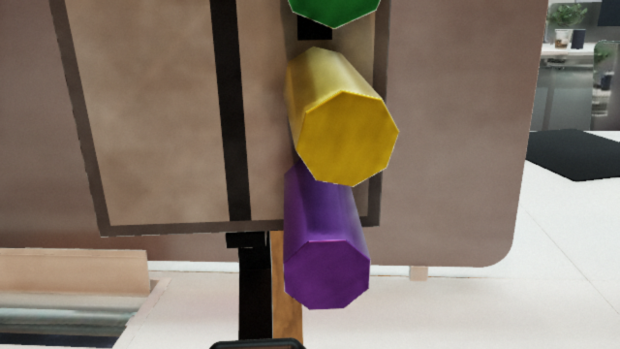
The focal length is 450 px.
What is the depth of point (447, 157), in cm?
48.5
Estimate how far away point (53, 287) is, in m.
0.54
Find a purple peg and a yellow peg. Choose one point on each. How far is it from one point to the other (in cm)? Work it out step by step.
Purple peg: pixel (315, 235), depth ≈ 5.6 cm
Yellow peg: pixel (325, 134), depth ≈ 5.0 cm
Gap across the image ≈ 1.2 cm
Depth gap = 5.6 - 5.0 = 0.6 cm
Total distance = sqrt(gap across the image^2 + depth gap^2) = sqrt(1.2^2 + 0.6^2) = 1.3 cm
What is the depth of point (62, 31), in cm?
6.9
